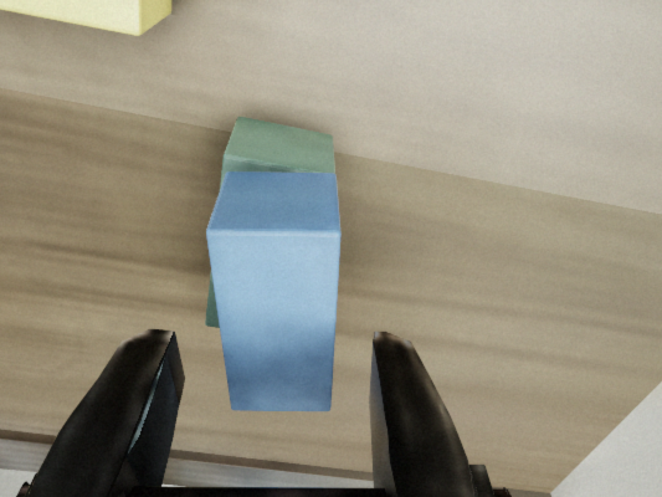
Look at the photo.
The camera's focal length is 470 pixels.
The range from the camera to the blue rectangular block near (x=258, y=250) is 10.0 cm.
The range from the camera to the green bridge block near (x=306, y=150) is 13.0 cm.
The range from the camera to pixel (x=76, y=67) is 13.0 cm.
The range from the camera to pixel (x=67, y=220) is 15.9 cm.
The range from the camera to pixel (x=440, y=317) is 19.0 cm.
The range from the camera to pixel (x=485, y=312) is 18.9 cm.
